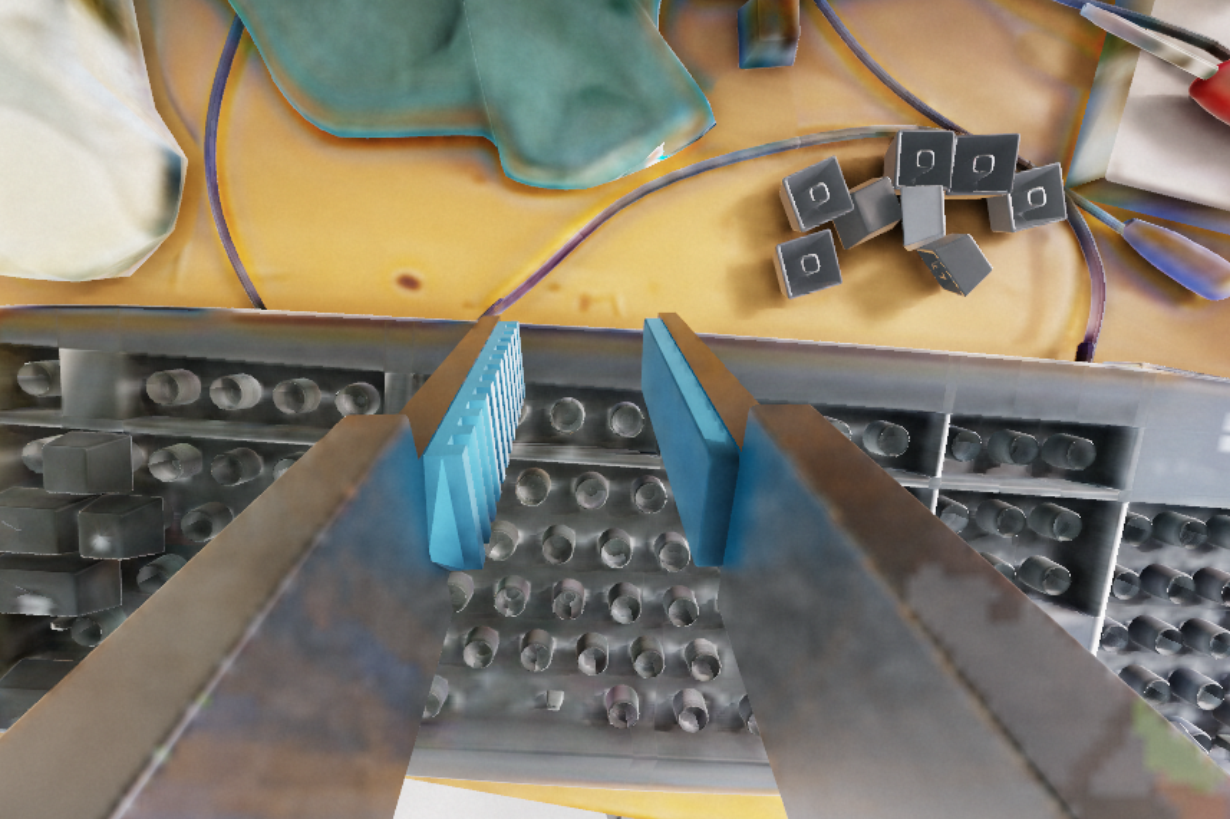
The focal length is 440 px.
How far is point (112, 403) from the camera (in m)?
0.130
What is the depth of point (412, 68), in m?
0.131
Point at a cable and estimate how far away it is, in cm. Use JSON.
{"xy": [741, 155], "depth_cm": 14.2}
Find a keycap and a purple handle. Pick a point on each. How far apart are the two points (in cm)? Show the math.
Keycap: at (768, 43), depth ≈ 13.4 cm
Purple handle: at (1143, 237), depth ≈ 14.5 cm
Difference across the image ≈ 14.0 cm
Depth difference = 14.5 - 13.4 = 1.1 cm
Total distance = sqrt(difference across the image^2 + depth difference^2) = sqrt(14.0^2 + 1.1^2) = 14.0 cm
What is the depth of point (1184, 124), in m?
0.136
